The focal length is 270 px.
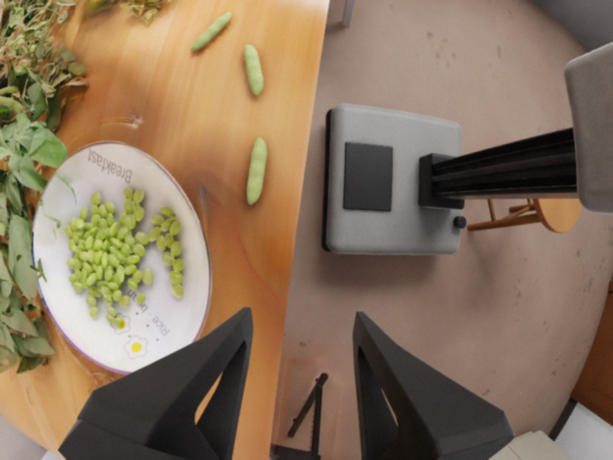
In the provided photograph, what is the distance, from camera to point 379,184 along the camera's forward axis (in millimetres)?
786

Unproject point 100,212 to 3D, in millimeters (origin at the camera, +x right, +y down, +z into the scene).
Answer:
(-182, -15, 195)

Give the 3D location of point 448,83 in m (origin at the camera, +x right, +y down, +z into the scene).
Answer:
(0.623, -0.640, 0.966)

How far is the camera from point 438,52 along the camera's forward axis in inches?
37.46

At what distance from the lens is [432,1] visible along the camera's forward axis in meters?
0.93

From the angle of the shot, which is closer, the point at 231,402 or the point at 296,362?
the point at 231,402

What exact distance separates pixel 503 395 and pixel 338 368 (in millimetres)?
1145

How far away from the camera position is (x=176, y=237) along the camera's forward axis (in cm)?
20.9

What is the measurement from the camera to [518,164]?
0.38 metres

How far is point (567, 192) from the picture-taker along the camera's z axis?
0.920 feet

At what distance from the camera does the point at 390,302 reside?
102.5 cm

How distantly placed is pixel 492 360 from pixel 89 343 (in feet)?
5.29

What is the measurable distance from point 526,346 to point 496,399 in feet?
1.20

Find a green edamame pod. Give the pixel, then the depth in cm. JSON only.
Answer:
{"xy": [258, 148], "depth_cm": 21.0}

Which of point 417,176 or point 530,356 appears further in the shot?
point 530,356

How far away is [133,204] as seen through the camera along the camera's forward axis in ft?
0.67

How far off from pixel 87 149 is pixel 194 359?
0.709ft

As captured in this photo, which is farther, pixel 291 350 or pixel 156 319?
pixel 291 350
